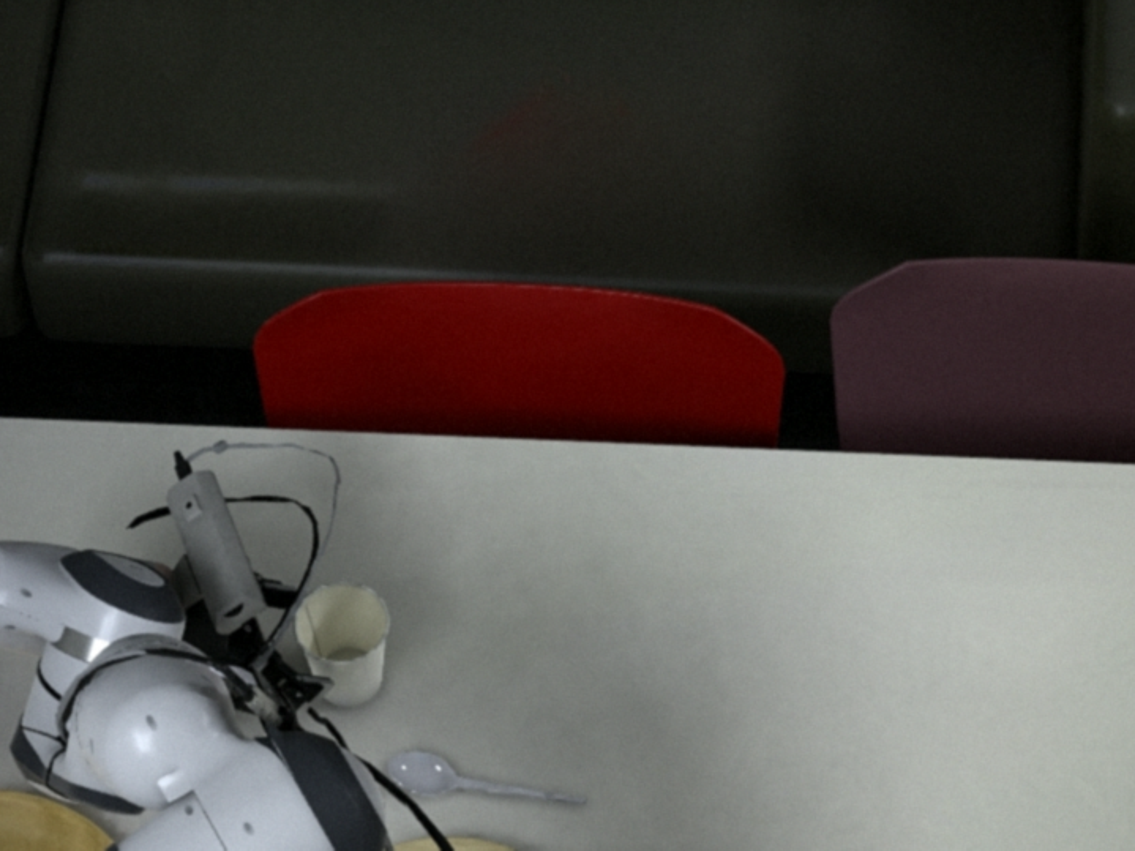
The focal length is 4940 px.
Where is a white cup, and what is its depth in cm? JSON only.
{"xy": [354, 624], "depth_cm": 403.3}
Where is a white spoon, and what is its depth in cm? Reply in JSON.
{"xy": [434, 774], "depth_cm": 399.3}
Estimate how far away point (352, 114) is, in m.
4.880
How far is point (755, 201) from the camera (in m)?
4.815
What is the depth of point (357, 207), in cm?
481.4
